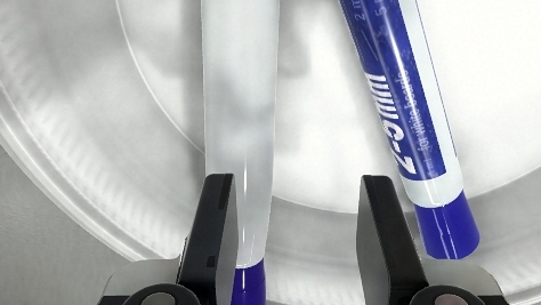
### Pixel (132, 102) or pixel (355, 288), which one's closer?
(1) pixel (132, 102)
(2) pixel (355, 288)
(1) pixel (132, 102)

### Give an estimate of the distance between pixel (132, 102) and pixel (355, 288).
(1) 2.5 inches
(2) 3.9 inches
(2) 3.9 inches

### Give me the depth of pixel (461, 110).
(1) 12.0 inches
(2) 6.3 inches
(2) 6.3 inches

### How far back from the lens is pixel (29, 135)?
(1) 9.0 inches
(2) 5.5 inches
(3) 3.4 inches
(2) 5.5 inches

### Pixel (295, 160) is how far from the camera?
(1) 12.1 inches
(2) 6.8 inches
(2) 6.8 inches

